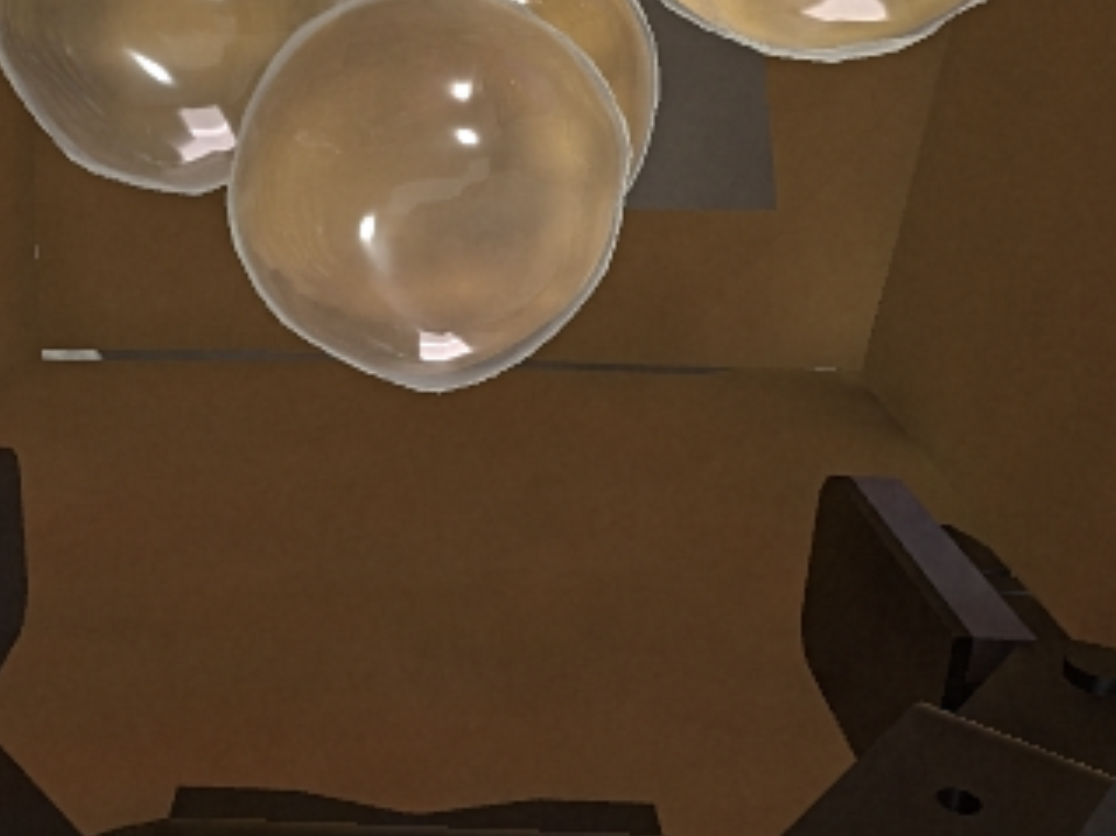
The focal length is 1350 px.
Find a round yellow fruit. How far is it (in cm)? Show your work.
Pixel: (348, 187)
Edges: (269, 63), (585, 300)
Size in pixels = sqrt((585 - 269)^2 + (300 - 63)^2) = 395 px
Real size ≈ 7.5 cm
Distance = focal length * real size / size in pixels = 1350 * 7.5 / 395 = 25.6 cm
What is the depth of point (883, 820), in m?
0.075
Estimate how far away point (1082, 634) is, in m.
0.268
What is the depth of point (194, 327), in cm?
41.7
